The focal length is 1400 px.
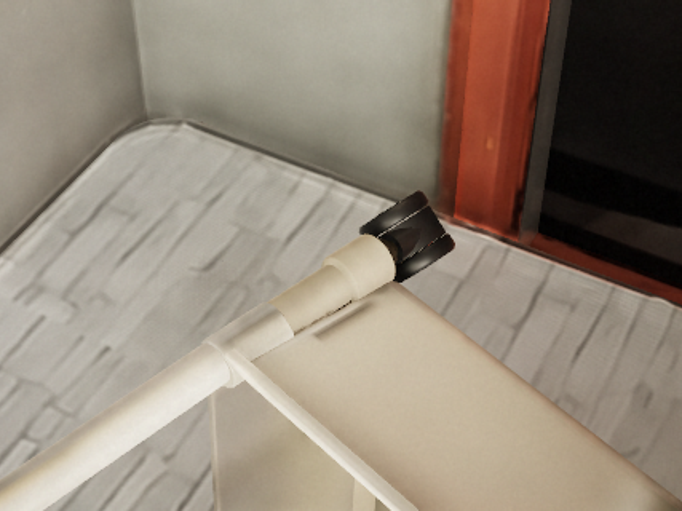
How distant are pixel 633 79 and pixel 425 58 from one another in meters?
0.124

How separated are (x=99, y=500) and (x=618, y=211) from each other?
374mm

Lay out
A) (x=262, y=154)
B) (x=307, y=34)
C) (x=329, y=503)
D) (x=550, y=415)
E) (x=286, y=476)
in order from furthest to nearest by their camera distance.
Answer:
(x=262, y=154) > (x=307, y=34) > (x=329, y=503) > (x=286, y=476) > (x=550, y=415)

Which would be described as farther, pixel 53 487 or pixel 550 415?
pixel 550 415

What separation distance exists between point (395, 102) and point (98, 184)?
207 mm

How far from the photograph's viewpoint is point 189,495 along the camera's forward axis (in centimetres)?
75.6

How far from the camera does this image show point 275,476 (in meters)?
0.561

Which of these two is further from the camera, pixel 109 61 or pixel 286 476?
pixel 109 61

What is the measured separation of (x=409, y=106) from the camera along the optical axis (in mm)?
876

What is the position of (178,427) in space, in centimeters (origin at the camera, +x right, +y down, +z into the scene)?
(-9.1, 9.6, 78.9)

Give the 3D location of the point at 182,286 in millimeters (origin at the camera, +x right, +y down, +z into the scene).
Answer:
(-97, 19, 866)

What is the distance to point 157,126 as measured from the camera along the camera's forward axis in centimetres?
97.4

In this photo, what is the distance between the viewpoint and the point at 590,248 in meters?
0.928

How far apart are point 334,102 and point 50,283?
8.41 inches

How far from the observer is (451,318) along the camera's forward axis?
84.7cm

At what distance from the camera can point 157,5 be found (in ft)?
3.051

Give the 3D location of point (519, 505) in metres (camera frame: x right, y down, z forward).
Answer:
(0.056, 0.078, 0.439)

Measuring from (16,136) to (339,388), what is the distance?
1.517 feet

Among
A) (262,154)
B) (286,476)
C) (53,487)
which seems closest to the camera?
(53,487)

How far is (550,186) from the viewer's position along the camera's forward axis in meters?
0.910

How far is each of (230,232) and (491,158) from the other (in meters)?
0.172

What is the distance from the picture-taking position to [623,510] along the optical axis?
1.450 feet
